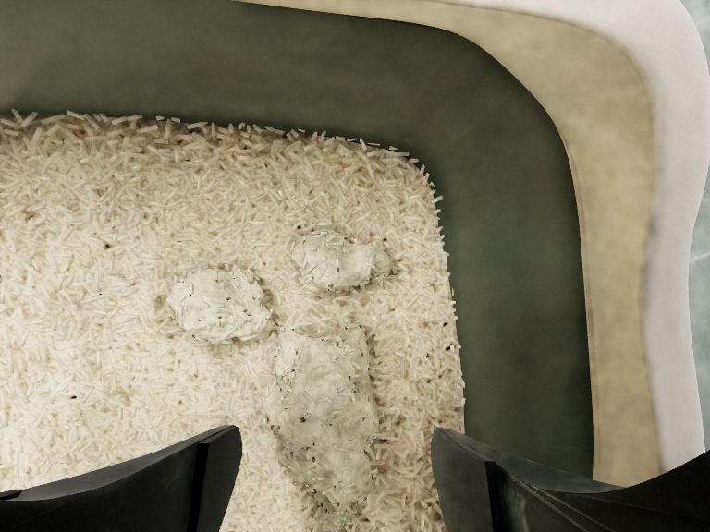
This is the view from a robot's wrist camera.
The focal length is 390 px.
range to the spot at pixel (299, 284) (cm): 16.2
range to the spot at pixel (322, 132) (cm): 16.2
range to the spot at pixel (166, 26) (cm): 10.9
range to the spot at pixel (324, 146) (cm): 16.3
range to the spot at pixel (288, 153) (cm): 16.1
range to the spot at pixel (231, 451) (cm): 11.9
